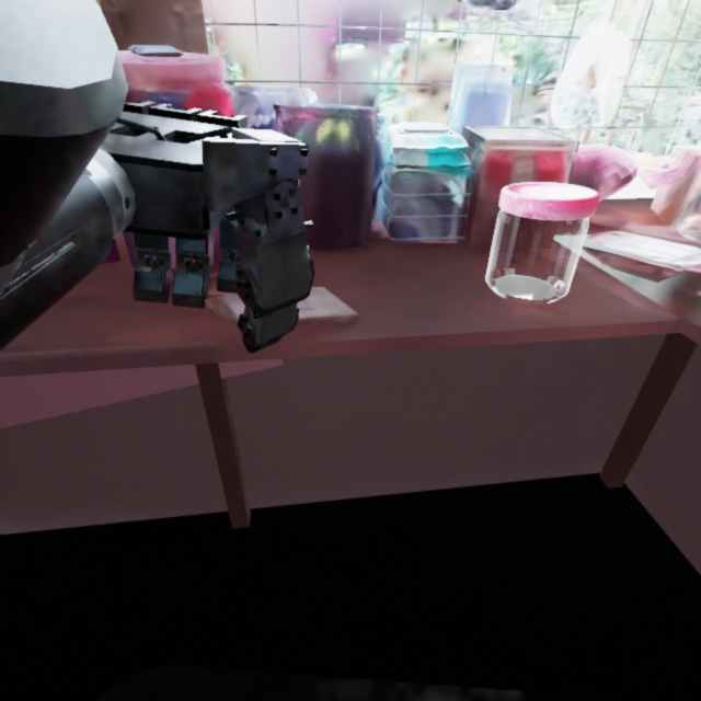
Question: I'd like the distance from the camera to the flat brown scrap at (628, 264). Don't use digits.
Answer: four hundred eighty-two millimetres

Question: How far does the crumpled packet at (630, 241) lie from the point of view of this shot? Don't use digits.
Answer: five hundred thirty-two millimetres

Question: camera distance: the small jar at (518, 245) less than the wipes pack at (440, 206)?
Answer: yes

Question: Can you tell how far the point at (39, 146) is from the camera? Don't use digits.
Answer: twenty-eight millimetres

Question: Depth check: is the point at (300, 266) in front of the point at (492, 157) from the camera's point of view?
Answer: yes

